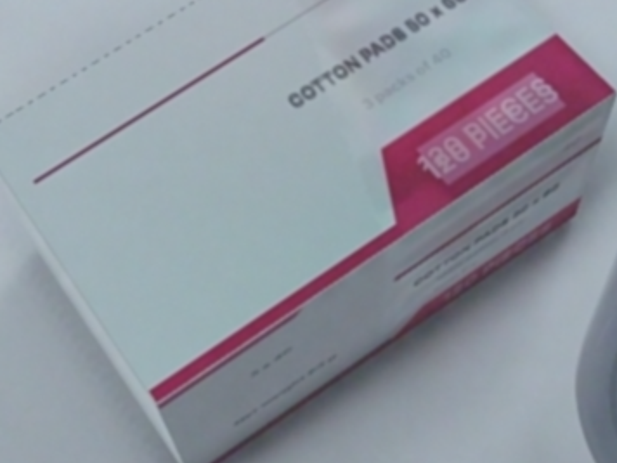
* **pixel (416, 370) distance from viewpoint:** 0.324 m.
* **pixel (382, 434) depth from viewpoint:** 0.317 m.
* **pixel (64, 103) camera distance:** 0.287 m.
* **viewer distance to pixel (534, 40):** 0.290 m.
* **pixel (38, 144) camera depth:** 0.283 m.
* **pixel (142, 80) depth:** 0.289 m.
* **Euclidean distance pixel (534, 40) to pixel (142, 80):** 0.090 m.
